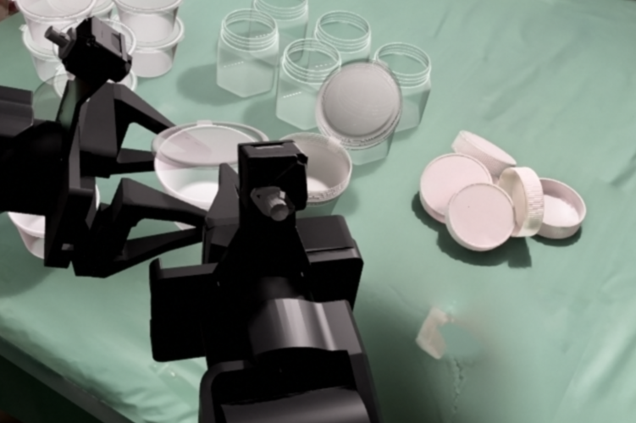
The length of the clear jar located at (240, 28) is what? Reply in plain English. close to 3.4 inches
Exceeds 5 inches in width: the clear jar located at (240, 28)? no
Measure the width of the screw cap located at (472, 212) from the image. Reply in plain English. That'd be about 2.2 inches.
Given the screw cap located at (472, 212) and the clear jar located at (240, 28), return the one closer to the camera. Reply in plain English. That would be the screw cap.
